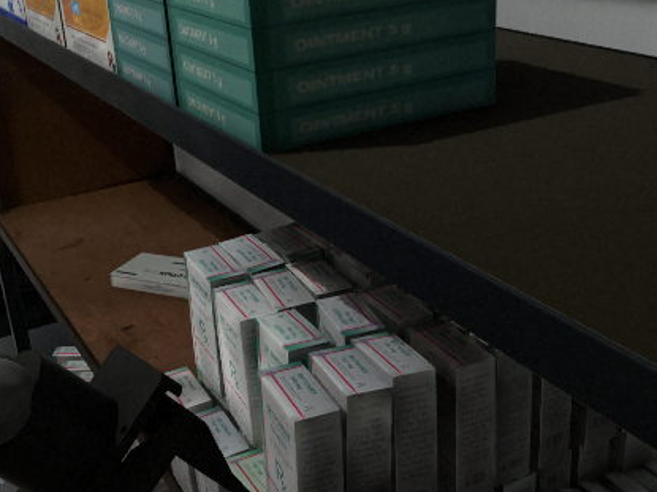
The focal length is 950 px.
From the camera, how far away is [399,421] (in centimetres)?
59.9

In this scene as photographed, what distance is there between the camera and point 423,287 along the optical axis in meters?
0.387

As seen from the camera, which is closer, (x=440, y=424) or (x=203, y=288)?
(x=440, y=424)

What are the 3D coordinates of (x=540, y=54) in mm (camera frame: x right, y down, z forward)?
(157, -142, 713)

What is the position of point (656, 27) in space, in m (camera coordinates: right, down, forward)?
(0.232, -0.155, 0.684)

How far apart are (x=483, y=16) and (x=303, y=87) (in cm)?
12.4

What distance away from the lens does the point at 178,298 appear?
123.3cm

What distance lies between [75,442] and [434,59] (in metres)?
0.298

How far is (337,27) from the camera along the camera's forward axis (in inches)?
20.42

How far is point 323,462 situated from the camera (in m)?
0.576

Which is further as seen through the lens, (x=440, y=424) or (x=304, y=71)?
(x=440, y=424)

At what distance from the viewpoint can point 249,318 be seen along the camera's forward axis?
68.6 centimetres

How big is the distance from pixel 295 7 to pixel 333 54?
0.117ft

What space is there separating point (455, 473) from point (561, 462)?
4.33 inches

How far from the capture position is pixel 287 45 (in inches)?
19.96

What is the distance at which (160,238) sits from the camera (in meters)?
1.433

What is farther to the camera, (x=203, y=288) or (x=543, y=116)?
(x=203, y=288)

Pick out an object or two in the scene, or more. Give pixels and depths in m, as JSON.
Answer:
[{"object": "teal box", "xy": [352, 62], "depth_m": 0.530}]
